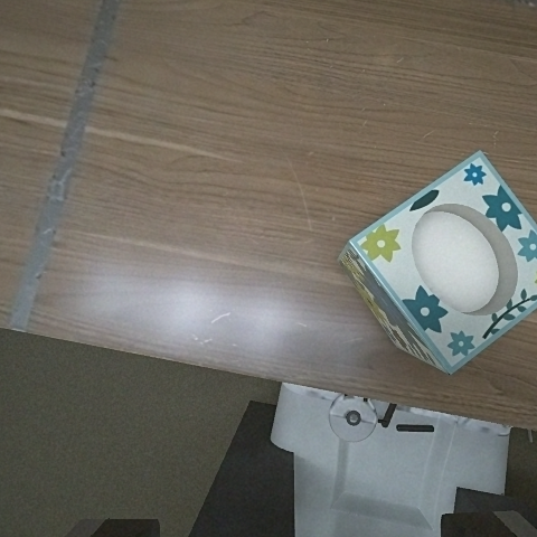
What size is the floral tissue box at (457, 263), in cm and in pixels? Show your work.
True size ≈ 14.4 cm
Edge pixels: (379, 323), (526, 211)
Apparent size = sqrt((526 - 379)^2 + (323 - 211)^2) = 185 px
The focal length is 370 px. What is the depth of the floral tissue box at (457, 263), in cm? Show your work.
Depth = focal length * true size / apparent size = 370 * 14.4 / 185 = 28.8 cm
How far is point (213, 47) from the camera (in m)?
0.40
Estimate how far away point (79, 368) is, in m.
1.19
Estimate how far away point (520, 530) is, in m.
0.07
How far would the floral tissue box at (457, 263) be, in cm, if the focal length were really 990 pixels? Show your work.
Depth = focal length * true size / apparent size = 990 * 14.4 / 185 = 77.1 cm
